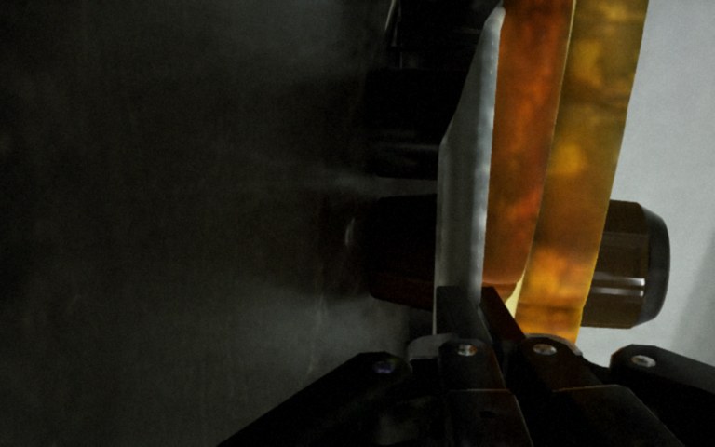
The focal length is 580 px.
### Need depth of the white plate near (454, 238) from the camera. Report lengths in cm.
Depth: 16.9cm.

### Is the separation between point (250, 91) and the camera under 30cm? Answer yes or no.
Yes

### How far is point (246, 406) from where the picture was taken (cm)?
Roughly 24.1cm.

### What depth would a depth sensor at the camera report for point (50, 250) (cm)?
Estimated at 12.5cm.

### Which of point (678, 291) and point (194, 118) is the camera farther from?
That would be point (678, 291).

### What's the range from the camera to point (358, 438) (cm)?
Looks like 12.0cm.

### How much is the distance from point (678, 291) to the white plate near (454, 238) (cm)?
Best guess: 65.5cm.

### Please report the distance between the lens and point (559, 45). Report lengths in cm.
Approximately 16.3cm.

